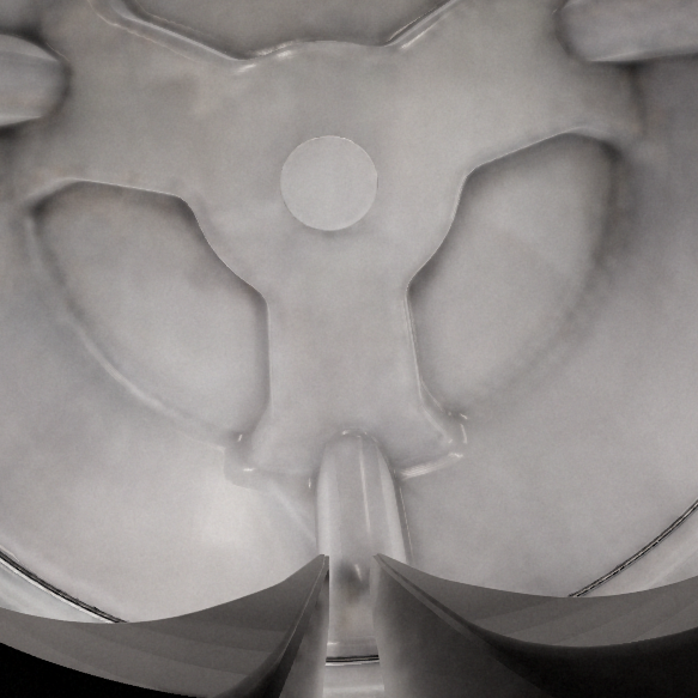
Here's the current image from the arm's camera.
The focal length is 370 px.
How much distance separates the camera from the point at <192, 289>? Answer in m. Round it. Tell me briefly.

Maybe 0.12 m.

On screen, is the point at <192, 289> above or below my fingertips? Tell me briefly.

The point at <192, 289> appears above the fingertips in the frame.

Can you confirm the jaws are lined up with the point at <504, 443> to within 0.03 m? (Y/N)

N

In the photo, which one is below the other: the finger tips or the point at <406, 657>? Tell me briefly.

The point at <406, 657> appears below the finger tips in the photo.

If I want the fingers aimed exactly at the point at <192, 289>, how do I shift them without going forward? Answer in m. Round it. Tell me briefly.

Move 0.05 m to the left and 0.06 m up to align with the point at <192, 289>.

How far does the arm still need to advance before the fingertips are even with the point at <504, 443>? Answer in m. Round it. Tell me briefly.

0.05 m more.

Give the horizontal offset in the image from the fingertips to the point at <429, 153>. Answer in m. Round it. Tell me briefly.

It's 0.02 m to the right.

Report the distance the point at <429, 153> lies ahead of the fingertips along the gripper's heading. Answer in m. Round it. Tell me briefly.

Approximately 0.03 m.

